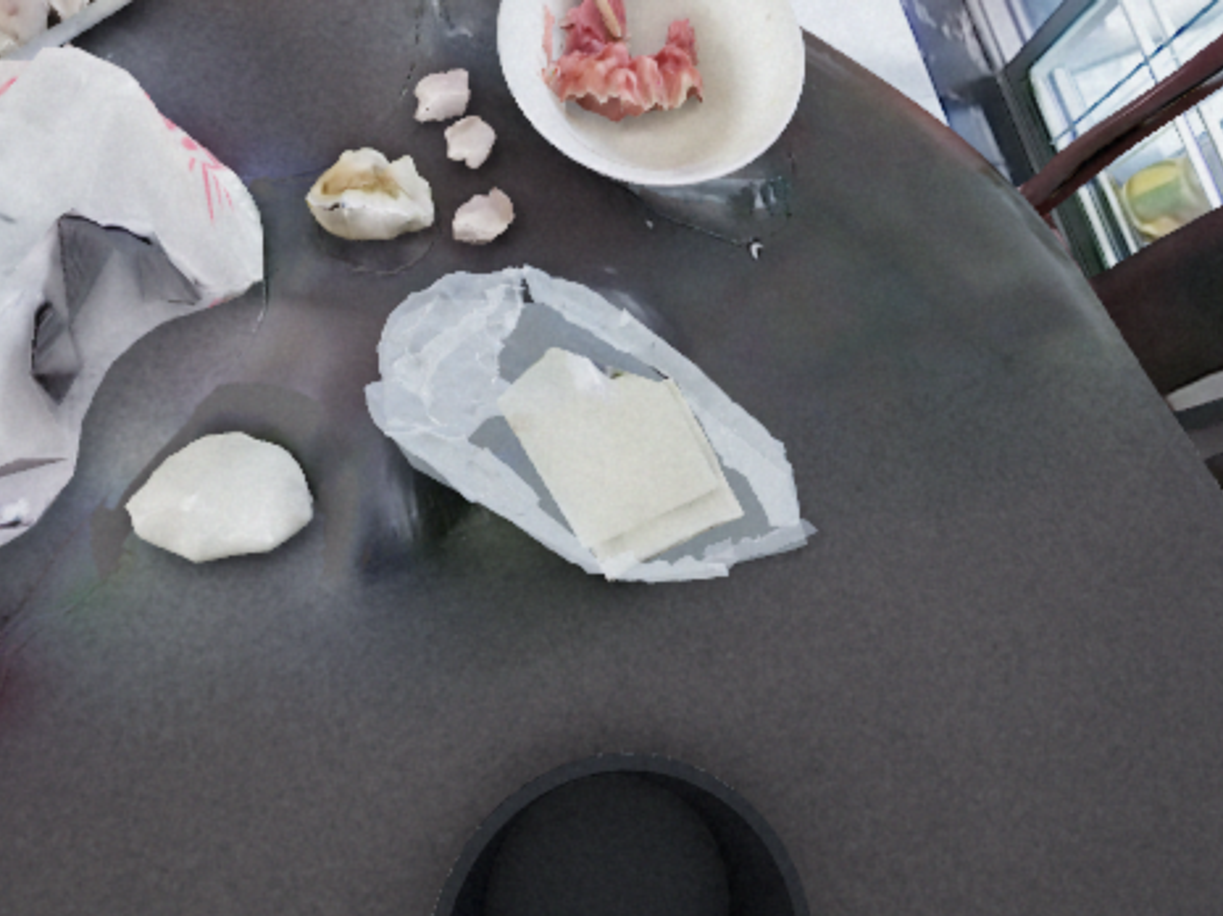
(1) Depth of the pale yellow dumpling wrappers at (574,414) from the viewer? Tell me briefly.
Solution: It's 40.4 cm away.
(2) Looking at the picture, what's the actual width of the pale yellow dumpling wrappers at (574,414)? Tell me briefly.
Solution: Approximately 8.8 cm.
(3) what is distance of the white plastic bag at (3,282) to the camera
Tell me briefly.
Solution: About 32.0 cm from the camera.
